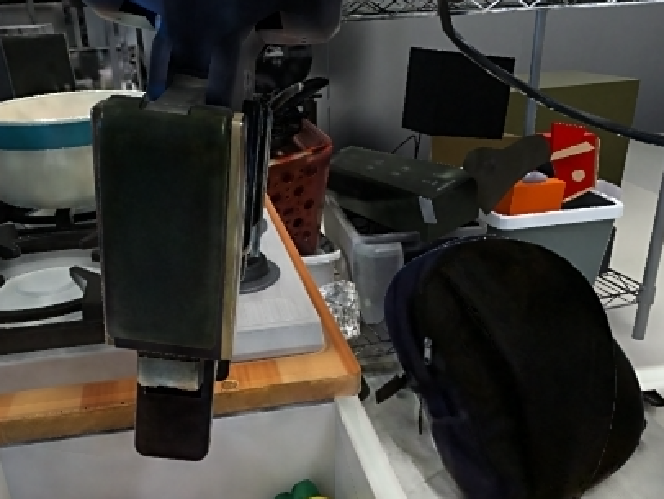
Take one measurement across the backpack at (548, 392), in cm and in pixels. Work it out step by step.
Real size ≈ 42.8 cm
Opposite edges: (391, 341), (645, 424)
Size in the image = √((645 - 391)² + (424 - 341)²) = 267 px
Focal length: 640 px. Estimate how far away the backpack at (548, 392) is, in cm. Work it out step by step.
Depth = focal length · real size / size in the image = 640 · 42.8 / 267 = 102.6 cm
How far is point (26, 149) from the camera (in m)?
0.393
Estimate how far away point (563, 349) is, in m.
0.881
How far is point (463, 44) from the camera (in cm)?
32.7
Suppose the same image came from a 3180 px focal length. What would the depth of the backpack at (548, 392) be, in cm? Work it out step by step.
Depth = focal length · real size / size in the image = 3180 · 42.8 / 267 = 509.8 cm
